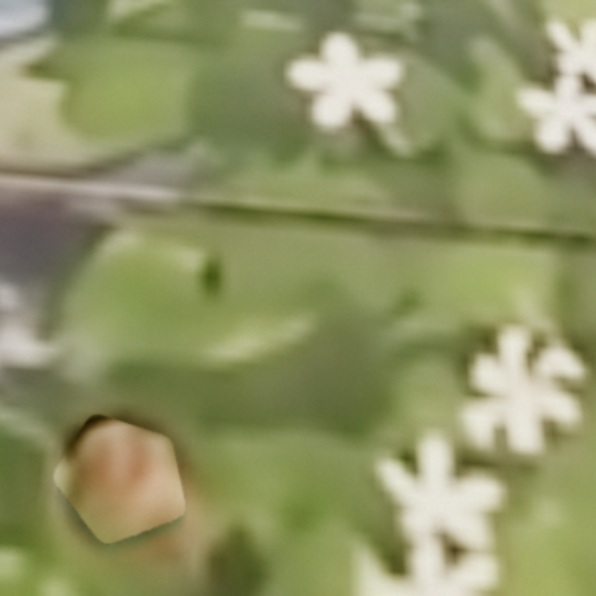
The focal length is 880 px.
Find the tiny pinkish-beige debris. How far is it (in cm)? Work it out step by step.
Location: (125, 489)
Edge pixels: (94, 414), (140, 532)
Span in pixels = √((140 − 94)² + (532 − 414)²) = 127 px
True span ≈ 2.1 cm
Distance = focal length × true span / span in pixels = 880 × 2.1 / 127 = 14.6 cm
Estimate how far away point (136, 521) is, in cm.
13.8
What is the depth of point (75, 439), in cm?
14.3
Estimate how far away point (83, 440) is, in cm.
14.3
